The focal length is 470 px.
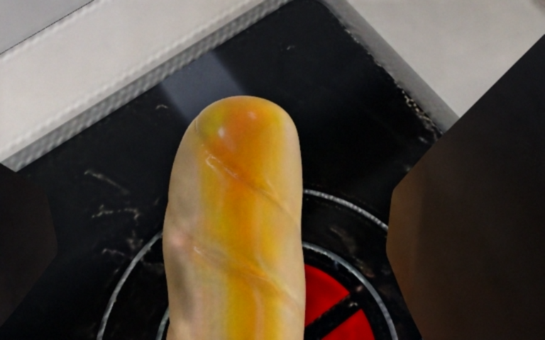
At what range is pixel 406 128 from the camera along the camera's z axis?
134 millimetres

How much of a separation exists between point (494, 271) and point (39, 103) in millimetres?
144

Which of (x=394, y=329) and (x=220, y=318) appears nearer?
(x=220, y=318)

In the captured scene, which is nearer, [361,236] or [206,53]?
[361,236]

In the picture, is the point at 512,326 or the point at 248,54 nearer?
the point at 512,326

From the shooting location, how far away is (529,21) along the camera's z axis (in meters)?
0.149

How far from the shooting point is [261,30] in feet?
0.483

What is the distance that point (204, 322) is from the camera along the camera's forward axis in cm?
9.3

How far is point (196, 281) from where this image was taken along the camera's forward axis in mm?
96

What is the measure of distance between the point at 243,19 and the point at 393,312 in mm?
98

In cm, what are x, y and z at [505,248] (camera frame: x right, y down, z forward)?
(2.0, 0.7, 4.0)

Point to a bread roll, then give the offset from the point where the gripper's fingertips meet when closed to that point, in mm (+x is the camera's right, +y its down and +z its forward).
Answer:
(228, 234), offset (-1, 6, 23)

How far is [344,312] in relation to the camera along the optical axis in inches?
4.67

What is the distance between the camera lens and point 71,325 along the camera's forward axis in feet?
0.395

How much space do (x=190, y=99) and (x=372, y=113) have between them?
0.054 metres

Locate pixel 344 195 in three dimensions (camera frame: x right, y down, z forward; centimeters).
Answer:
(2.0, 0.7, 12.9)

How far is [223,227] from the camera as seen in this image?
0.098 metres

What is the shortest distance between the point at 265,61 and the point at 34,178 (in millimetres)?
76
